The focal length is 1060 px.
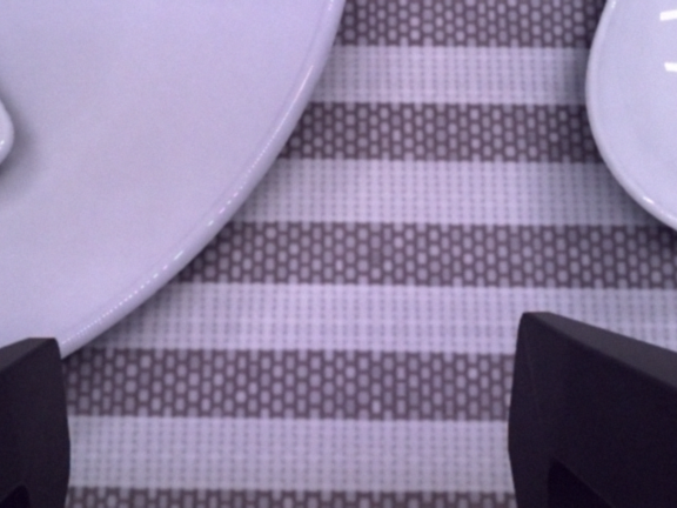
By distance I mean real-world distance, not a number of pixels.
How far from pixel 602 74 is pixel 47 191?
0.311 ft

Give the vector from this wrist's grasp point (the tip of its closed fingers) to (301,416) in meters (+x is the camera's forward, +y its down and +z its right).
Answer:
(0.074, 0.014, -0.001)

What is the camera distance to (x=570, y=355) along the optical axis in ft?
0.25

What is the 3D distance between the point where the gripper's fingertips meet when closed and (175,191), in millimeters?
78

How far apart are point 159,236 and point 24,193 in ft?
0.09

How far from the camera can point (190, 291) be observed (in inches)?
6.98

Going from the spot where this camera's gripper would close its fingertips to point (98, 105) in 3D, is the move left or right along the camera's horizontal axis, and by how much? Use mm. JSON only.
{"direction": "left", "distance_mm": 36}

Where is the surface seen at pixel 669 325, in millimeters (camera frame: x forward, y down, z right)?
(179, 12, 55)

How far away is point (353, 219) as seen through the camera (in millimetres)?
182

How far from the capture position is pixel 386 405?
173 mm

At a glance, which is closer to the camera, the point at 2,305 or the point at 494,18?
the point at 2,305

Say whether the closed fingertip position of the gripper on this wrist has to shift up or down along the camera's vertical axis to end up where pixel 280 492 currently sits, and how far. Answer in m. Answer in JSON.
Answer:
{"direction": "down", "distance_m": 0.025}

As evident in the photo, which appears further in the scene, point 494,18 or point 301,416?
point 494,18

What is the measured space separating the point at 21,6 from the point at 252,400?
8.0 centimetres

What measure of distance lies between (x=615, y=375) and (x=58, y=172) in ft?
0.42

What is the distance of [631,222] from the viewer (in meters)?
0.18

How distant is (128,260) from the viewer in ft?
0.54

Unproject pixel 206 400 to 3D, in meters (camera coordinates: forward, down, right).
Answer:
(0.172, 0.024, -0.022)

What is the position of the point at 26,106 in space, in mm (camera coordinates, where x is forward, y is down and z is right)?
(179, -25, -53)

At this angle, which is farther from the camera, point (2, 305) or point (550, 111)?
point (550, 111)

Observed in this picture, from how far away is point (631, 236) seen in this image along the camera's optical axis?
183mm

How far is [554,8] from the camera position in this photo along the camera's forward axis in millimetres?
196

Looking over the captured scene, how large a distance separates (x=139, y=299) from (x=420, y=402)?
0.05 m

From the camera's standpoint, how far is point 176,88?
0.18 meters

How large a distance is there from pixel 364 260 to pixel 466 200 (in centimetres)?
2.1
